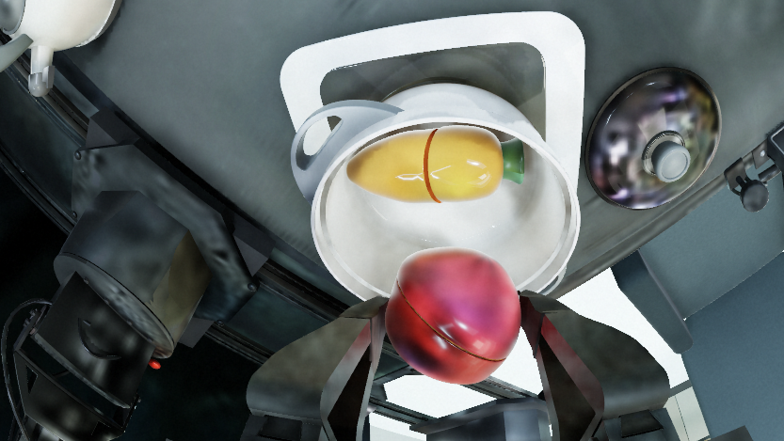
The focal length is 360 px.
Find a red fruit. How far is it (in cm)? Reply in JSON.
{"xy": [429, 279], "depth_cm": 12.0}
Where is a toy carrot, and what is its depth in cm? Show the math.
Location: (481, 153)
Endpoints: (428, 164), (524, 164)
Apparent span = 524 - 428 = 96 px
Actual span: about 4.3 cm
Distance = focal length * actual span / apparent span = 360 * 4.3 / 96 = 16.1 cm
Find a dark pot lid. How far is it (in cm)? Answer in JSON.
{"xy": [652, 133], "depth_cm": 20.5}
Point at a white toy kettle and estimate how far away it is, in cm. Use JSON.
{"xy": [85, 16], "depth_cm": 12.1}
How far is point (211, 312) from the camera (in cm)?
29.5
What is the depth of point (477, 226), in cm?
21.9
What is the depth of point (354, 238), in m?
0.186
